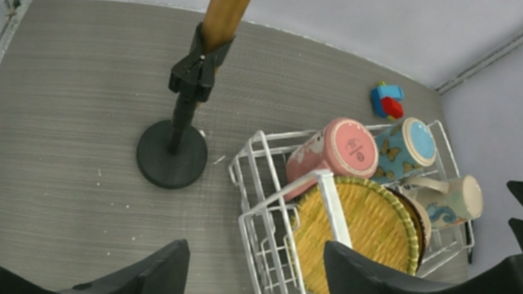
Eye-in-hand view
How far is the white wire dish rack @ (285, 220) beyond where the jaws currently end, along the gripper axis? Report lengths in inches. A rough figure will do.
Answer: About 5in along the axis.
What direction, left or right, puts the gripper in line with the white dish rack @ (325, 175)?
Answer: Right, no doubt.
Compute the distance along the gripper's forward axis from the finger tips to the white dish rack @ (325, 175). Report lengths in inches. A rough figure will do.
Answer: 3in more.
How far do the arm's fingertips sit from the point at (302, 259)? Report lengths in inches. A rough figure will do.
Answer: The fingertips are 11in from the point at (302, 259).
How far do the fingertips need to slide left or right to match up with the point at (309, 200)? Report lengths in inches. A rough figure will do.
Answer: I'd say 3in to the right.
Tell me if the white wire dish rack @ (285, 220) is further right than the fingers. True or false?
Answer: true
